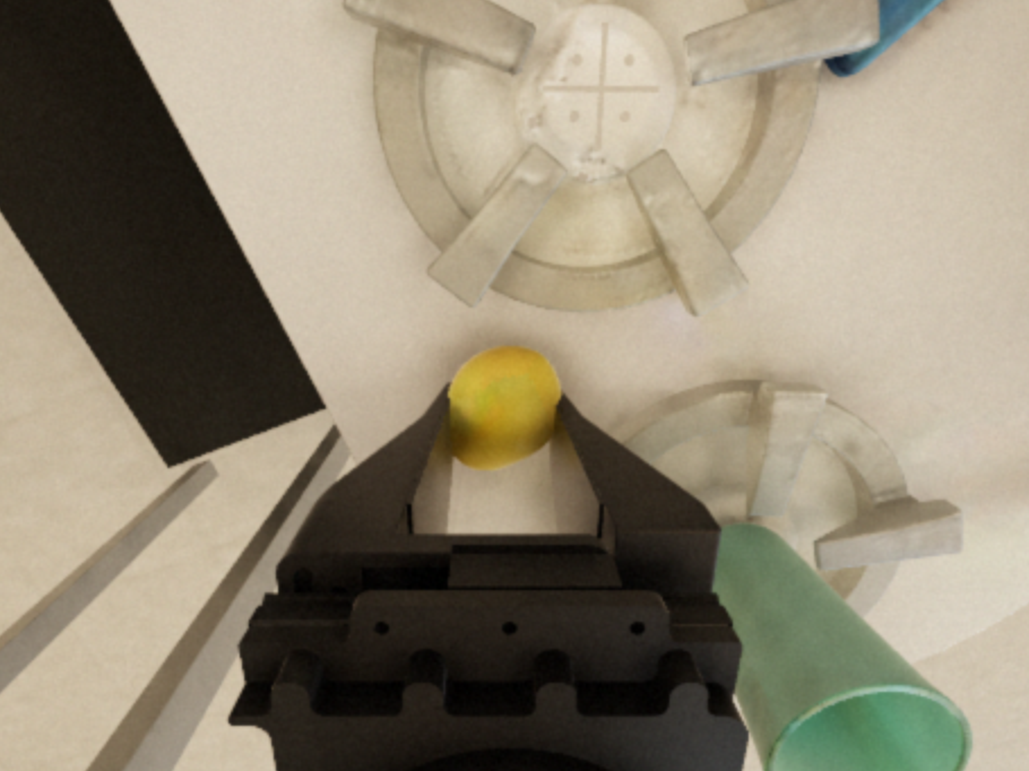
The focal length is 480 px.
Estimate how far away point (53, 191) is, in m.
0.63
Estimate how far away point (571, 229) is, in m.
0.16
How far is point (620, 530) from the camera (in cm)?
9.2
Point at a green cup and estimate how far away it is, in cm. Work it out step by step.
Pixel: (824, 661)
Edges: (753, 744), (869, 624)
Apparent size = √((869 − 753)² + (744 − 624)²) = 167 px
True size ≈ 4.4 cm
Depth = focal length × true size ÷ apparent size = 480 × 4.4 ÷ 167 = 12.6 cm
